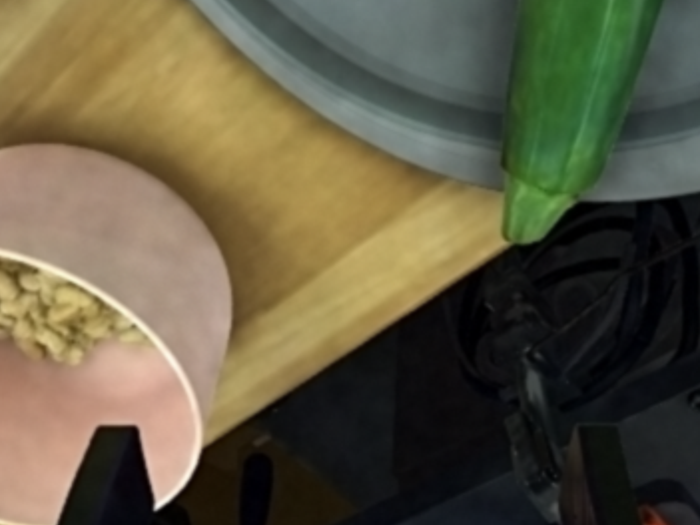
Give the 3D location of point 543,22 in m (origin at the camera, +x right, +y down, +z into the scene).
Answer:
(0.056, -0.069, 0.234)

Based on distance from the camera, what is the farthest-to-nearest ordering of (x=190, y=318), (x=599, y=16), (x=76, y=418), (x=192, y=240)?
(x=76, y=418) > (x=192, y=240) > (x=190, y=318) > (x=599, y=16)

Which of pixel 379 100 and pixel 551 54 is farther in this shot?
pixel 379 100

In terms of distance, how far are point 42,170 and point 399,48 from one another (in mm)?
125

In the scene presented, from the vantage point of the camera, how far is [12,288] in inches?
12.20

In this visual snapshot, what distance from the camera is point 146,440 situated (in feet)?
1.050

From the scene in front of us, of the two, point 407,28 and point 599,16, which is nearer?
point 599,16

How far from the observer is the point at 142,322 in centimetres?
23.5

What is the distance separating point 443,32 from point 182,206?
10.9 centimetres

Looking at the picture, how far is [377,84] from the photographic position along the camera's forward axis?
0.920 feet

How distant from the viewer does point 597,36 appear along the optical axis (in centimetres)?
22.8

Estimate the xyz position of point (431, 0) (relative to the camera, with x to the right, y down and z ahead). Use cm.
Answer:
(2.7, -8.5, 26.7)

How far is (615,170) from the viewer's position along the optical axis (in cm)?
28.5

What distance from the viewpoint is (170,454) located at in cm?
30.1

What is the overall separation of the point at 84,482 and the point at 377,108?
0.185 meters

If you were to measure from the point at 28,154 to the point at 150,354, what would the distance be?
110 millimetres

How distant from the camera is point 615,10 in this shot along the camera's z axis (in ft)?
0.732

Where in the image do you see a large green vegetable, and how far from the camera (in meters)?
(597, 38), 0.228 meters
